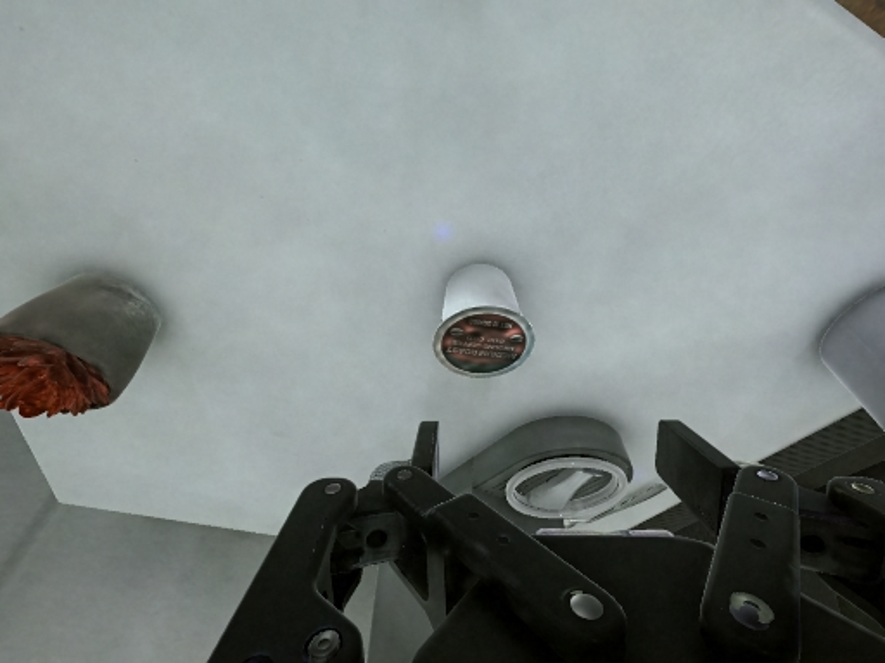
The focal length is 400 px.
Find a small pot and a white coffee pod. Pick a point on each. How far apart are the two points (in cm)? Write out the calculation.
Small pot: at (71, 368), depth ≈ 19.1 cm
White coffee pod: at (495, 325), depth ≈ 18.8 cm
Offset in the image plane ≈ 20.2 cm
Depth offset = 19.1 - 18.8 = 0.3 cm
Distance = √(offset in the image plane² + depth offset²) = √(20.2² + 0.3²) = 20.2 cm
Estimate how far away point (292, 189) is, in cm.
19.1
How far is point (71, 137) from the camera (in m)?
0.17
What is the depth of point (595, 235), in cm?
20.6
